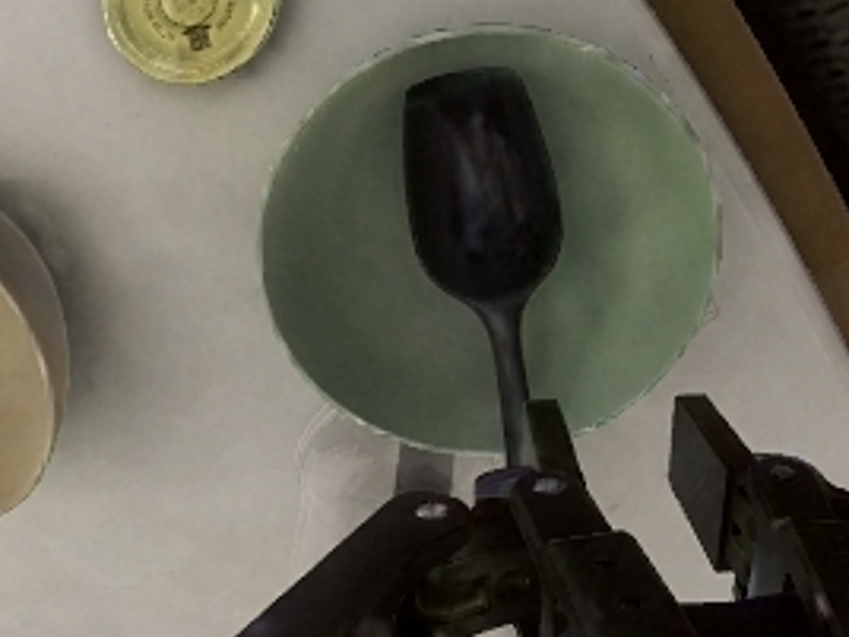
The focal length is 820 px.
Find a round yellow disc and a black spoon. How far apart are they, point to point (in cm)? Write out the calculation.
Round yellow disc: at (197, 7), depth: about 25.8 cm
Black spoon: at (502, 239), depth: about 29.6 cm
Offset across the image: about 13.4 cm
Depth offset = 29.6 - 25.8 = 3.8 cm
Straight-line distance = sqrt(offset across the image^2 + depth offset^2) = sqrt(13.4^2 + 3.8^2) = 13.9 cm
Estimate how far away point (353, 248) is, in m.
0.31
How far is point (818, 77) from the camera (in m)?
0.40
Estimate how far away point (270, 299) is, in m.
0.25
